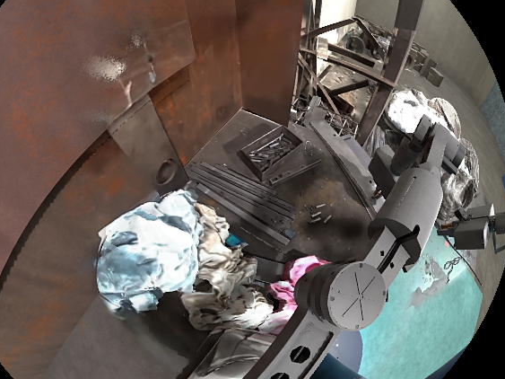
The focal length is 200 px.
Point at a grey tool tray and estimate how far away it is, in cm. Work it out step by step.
Pixel: (250, 166)
Opposite edges: (261, 137), (283, 164)
Span in the image = sqrt((283 - 261)^2 + (164 - 137)^2) = 35 px
Actual span ≈ 10.6 cm
Depth = focal length * actual span / span in the image = 200 * 10.6 / 35 = 60.6 cm
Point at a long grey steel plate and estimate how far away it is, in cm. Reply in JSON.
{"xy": [363, 183], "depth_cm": 50.2}
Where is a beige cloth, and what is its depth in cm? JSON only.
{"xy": [228, 307], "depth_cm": 36.2}
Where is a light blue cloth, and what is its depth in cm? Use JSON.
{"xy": [129, 258], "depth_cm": 39.3}
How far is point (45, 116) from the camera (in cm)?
16.2
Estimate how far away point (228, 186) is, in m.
0.547
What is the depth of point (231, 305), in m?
0.361
